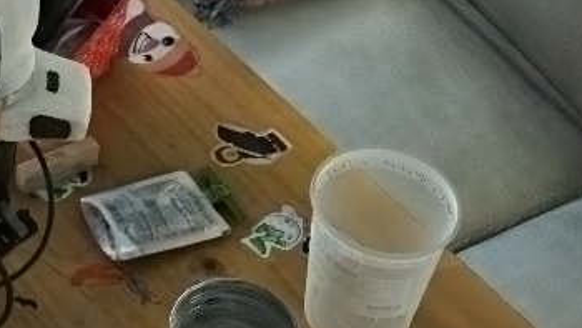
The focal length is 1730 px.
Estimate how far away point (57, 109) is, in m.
1.251
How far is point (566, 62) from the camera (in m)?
2.404
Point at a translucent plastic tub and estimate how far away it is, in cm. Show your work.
Location: (393, 192)
Endpoints: (312, 219), (429, 279)
Size in pixels = sqrt((429 - 312)**2 + (279 - 219)**2) = 131 px
Actual size ~ 10.3 cm
Distance = focal length * actual size / size in pixels = 1730 * 10.3 / 131 = 136.0 cm
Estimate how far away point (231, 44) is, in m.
2.510
